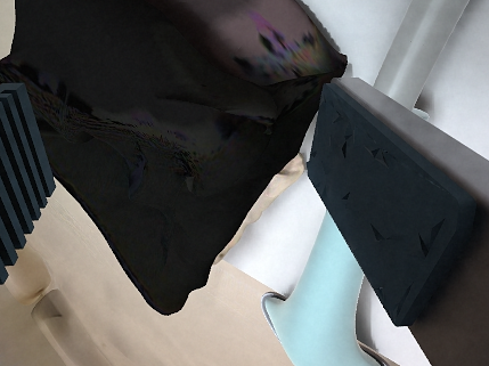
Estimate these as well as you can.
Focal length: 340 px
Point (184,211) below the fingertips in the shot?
Yes.
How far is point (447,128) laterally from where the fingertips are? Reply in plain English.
Measured left/right from the fingertips, point (447,128) sits 158 mm right.
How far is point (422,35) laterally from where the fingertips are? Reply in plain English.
Measured left/right from the fingertips, point (422,35) sits 117 mm right.
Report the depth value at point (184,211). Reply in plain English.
Seen from the camera, point (184,211) lies at a depth of 255 mm.
